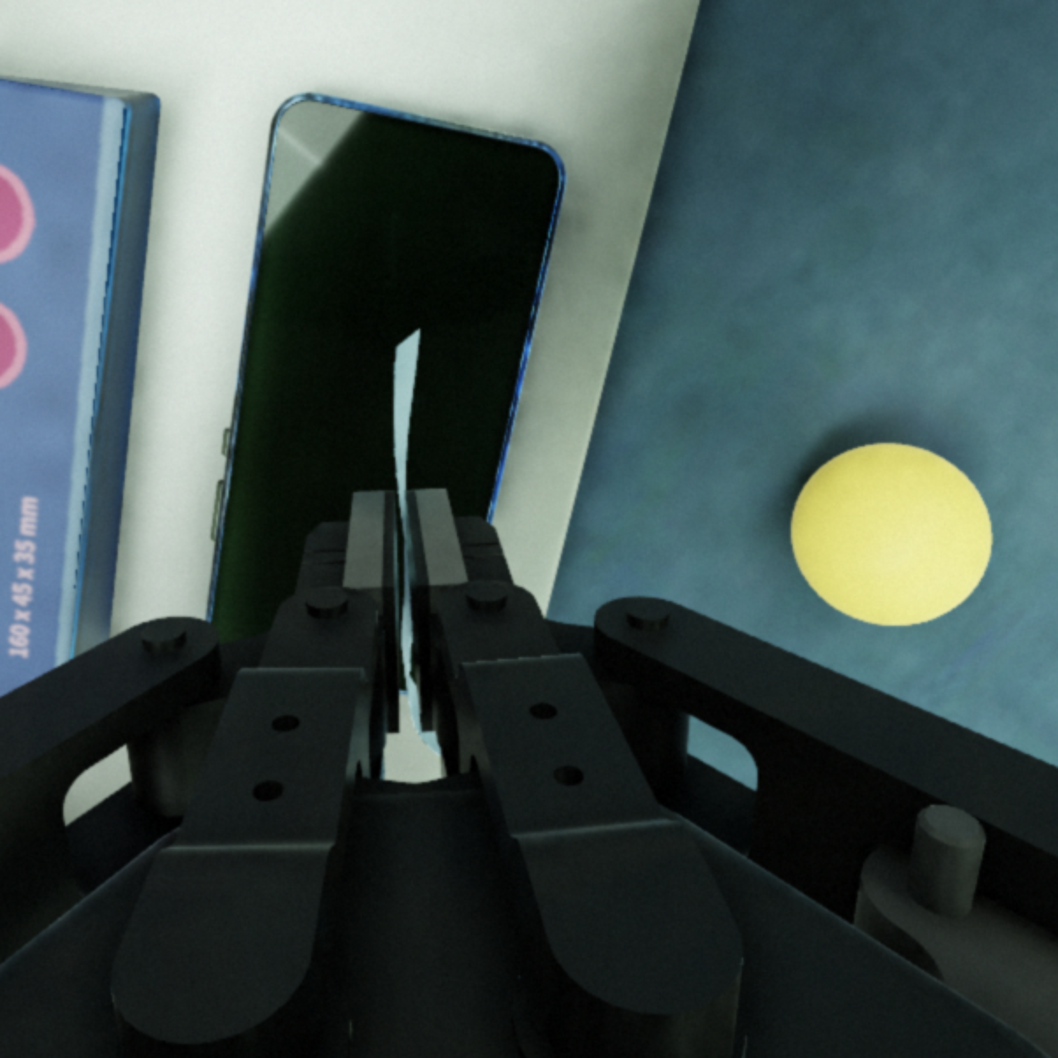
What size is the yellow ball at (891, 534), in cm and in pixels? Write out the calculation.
Real span ≈ 4.9 cm
Edge pixels: (891, 443), (891, 625)
Span in the image = 625 - 443 = 182 px
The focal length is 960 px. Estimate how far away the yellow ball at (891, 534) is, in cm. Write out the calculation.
Depth = focal length × real span / span in the image = 960 × 4.9 / 182 = 25.8 cm
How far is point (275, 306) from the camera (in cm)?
24.8
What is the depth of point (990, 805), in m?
0.081
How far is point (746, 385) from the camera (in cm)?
28.2
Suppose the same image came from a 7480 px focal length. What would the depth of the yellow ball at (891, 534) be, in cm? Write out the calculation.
Depth = focal length × real span / span in the image = 7480 × 4.9 / 182 = 201.4 cm
